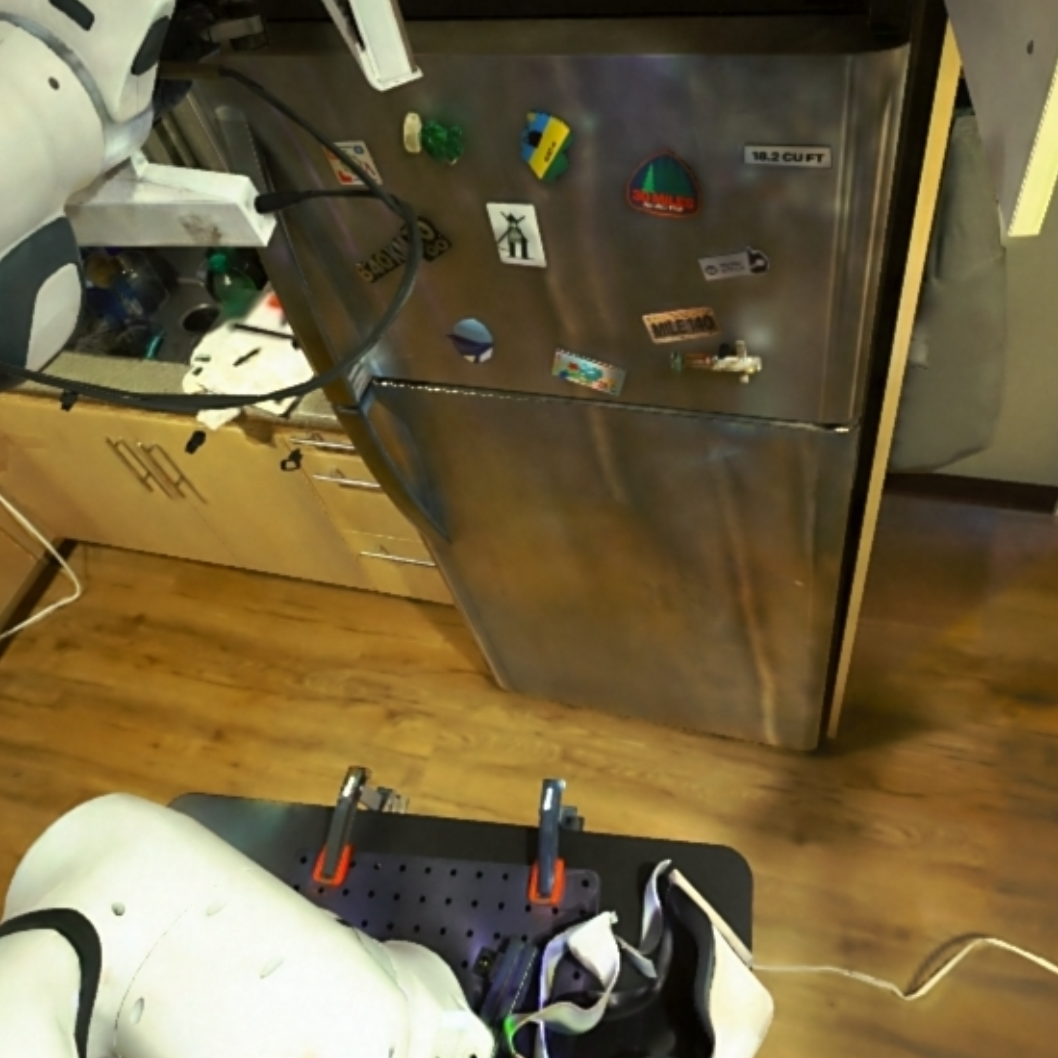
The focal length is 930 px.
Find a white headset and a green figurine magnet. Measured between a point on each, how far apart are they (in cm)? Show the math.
White headset: pixel (629, 1041), depth ≈ 77.6 cm
Green figurine magnet: pixel (441, 145), depth ≈ 94.3 cm
Difference in the image plane ≈ 82.7 cm
Depth difference = 94.3 − 77.6 = 16.7 cm
Distance = √(difference in the image plane² + depth difference²) = √(82.7² + 16.7²) = 84.4 cm
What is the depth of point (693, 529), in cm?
143.0
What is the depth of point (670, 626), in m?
1.717
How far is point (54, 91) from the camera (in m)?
0.439
